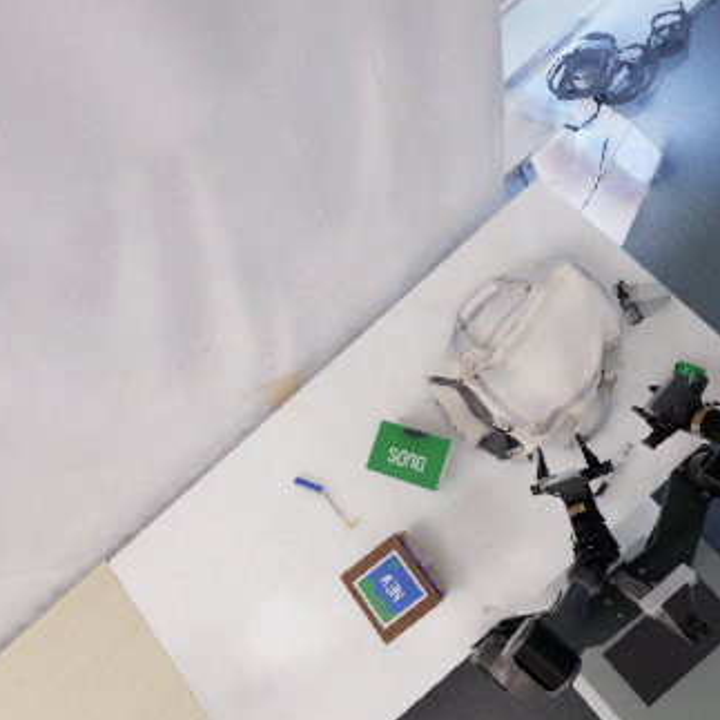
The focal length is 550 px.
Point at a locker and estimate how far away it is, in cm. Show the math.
Position in the image: (409, 547)
Opposite edges: (363, 610), (431, 557)
Apparent size = sqrt((431 - 363)^2 + (610 - 557)^2) = 86 px
Real size ≈ 18.0 cm
Depth = focal length * real size / apparent size = 550 * 18.0 / 86 = 115.1 cm
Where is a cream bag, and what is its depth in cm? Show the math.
Position in the image: (542, 335)
Opposite edges: (487, 452), (584, 265)
Apparent size = sqrt((584 - 487)^2 + (452 - 265)^2) = 211 px
Real size ≈ 46.4 cm
Depth = focal length * real size / apparent size = 550 * 46.4 / 211 = 120.9 cm
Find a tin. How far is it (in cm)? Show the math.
Position in the image: (431, 460)
Opposite edges: (374, 443), (447, 467)
Apparent size = sqrt((447 - 374)^2 + (467 - 443)^2) = 77 px
Real size ≈ 17.7 cm
Depth = focal length * real size / apparent size = 550 * 17.7 / 77 = 126.4 cm
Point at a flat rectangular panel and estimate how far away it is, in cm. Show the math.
Position in the image: (384, 585)
Opposite edges: (373, 566), (407, 612)
Apparent size = sqrt((407 - 373)^2 + (612 - 566)^2) = 57 px
Real size ≈ 11.7 cm
Depth = focal length * real size / apparent size = 550 * 11.7 / 57 = 112.9 cm
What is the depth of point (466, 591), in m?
1.262
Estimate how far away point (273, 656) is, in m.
1.312
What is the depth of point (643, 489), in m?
1.236
